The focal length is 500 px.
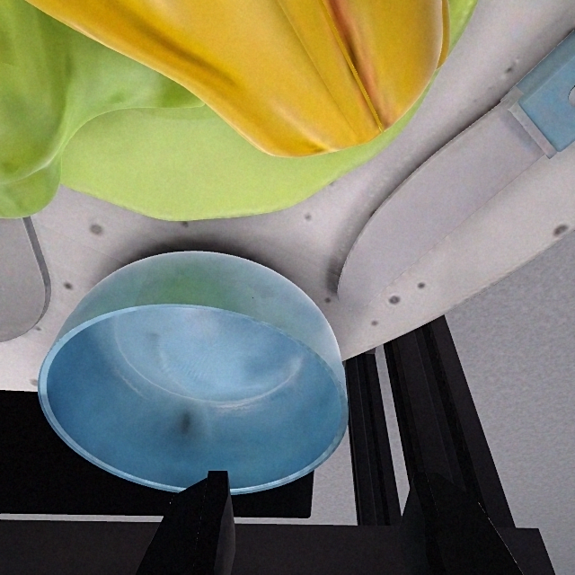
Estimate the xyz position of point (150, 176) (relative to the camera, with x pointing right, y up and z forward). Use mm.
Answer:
(-29, 23, 104)

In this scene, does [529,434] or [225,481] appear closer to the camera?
[225,481]

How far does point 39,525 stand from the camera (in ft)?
0.768

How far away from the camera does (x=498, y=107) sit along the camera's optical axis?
0.097 metres

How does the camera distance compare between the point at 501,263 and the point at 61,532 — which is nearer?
the point at 501,263

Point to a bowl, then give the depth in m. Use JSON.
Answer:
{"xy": [230, 345], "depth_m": 0.140}

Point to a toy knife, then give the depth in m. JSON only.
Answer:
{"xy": [525, 138], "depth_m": 0.100}

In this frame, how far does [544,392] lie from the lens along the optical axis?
39.99 inches

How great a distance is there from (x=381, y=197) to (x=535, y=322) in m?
0.889

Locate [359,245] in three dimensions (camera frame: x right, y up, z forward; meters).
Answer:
(0.017, 0.010, 0.118)

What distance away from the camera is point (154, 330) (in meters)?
0.137

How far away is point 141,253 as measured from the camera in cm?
12.6

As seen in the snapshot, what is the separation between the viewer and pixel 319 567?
0.724ft

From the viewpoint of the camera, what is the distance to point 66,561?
0.222 meters

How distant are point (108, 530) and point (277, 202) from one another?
0.199m

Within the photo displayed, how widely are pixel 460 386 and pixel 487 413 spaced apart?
2.718ft

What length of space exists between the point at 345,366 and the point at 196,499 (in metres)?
0.589

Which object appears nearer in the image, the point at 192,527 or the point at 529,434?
the point at 192,527

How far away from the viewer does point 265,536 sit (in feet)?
0.757
